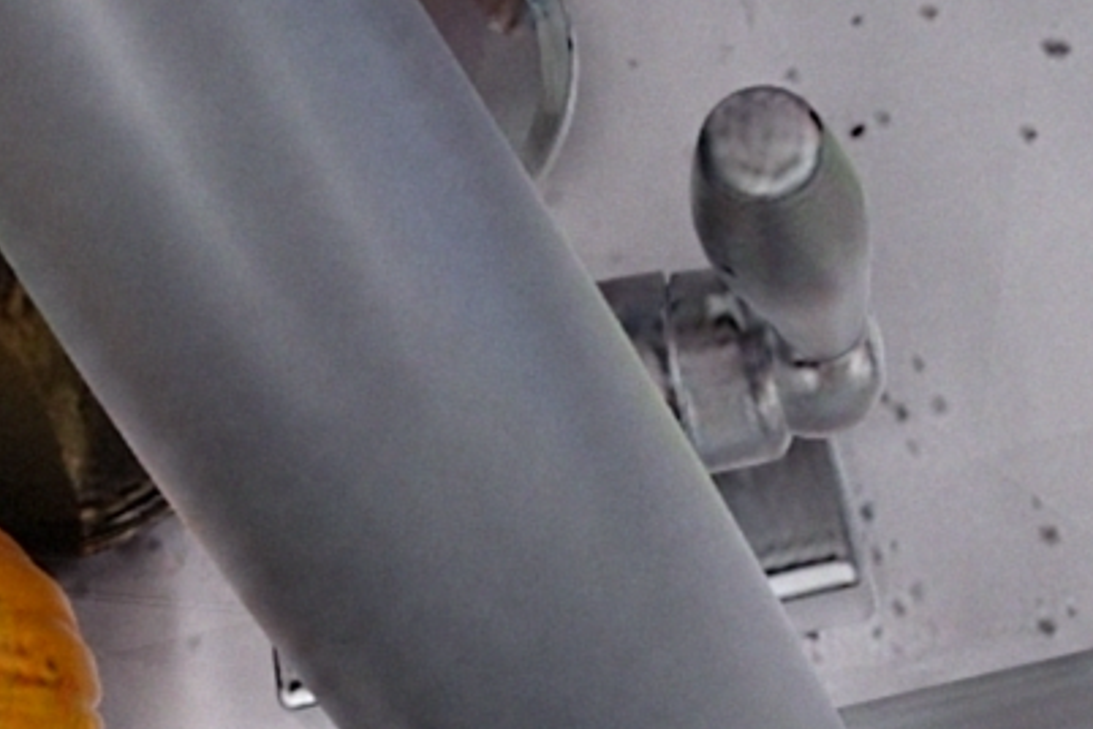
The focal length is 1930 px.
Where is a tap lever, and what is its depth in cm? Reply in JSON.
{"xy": [795, 246], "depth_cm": 22.1}
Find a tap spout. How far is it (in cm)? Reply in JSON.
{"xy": [542, 637], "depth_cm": 7.6}
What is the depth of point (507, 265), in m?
0.07
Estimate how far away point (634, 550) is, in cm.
7.8
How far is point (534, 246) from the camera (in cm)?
7.7
